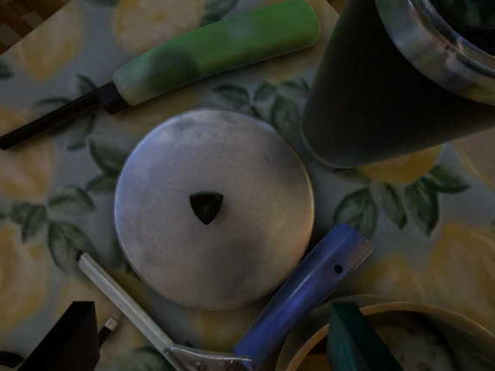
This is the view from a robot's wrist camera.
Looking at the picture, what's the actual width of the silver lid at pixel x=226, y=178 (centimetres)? 15.4 cm
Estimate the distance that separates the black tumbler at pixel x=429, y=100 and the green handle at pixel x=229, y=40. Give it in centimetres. 17.5 cm
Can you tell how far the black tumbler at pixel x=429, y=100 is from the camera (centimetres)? 9.9 cm
